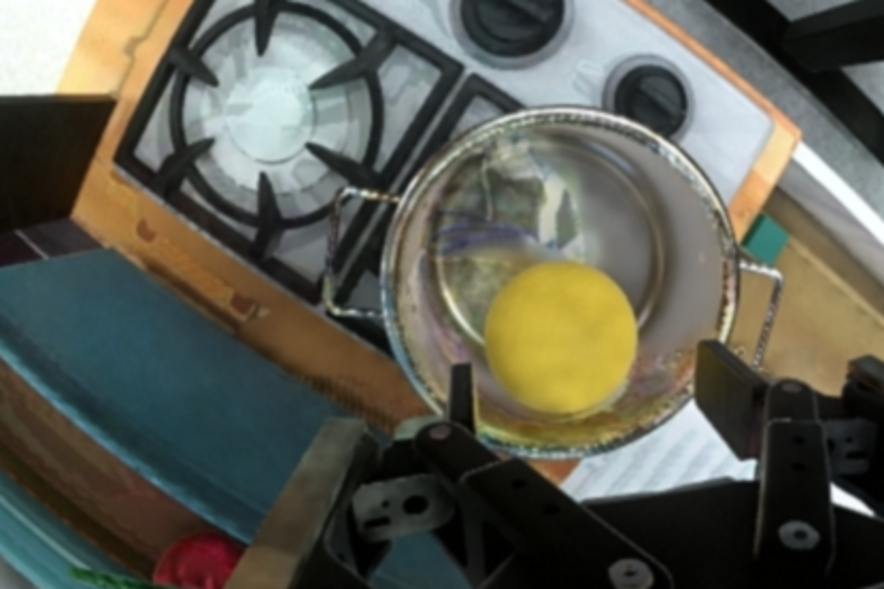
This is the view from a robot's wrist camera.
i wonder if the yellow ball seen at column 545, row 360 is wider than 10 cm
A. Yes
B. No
B.
